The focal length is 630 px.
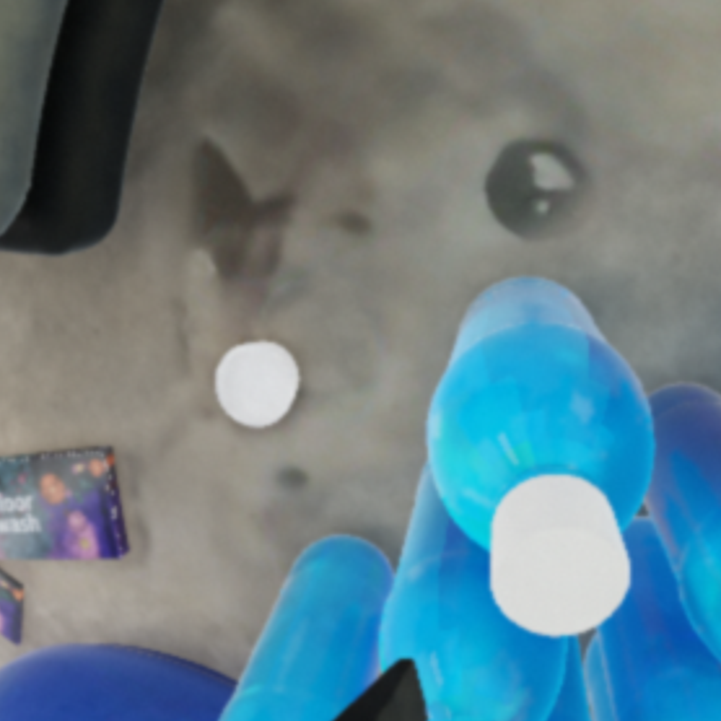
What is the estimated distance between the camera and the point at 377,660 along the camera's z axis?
1.089 feet

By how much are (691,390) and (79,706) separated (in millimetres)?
466

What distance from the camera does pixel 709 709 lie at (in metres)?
0.200

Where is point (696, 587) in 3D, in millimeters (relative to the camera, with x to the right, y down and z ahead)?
(121, 81, 195)

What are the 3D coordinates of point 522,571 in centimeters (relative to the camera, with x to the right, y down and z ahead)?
(3.3, 4.4, 12.3)

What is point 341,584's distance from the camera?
1.176ft

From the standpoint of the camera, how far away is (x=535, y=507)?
0.128m

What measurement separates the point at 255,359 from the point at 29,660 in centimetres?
33.4

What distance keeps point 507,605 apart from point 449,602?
0.087 m

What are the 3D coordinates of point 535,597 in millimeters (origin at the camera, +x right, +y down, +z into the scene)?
(36, 50, 123)

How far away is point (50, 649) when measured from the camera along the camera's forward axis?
47.7 centimetres

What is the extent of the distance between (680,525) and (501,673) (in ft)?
0.338

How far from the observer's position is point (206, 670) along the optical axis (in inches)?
19.36

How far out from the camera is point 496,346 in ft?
0.626

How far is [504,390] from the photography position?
0.169 meters

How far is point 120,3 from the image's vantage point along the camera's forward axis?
278mm
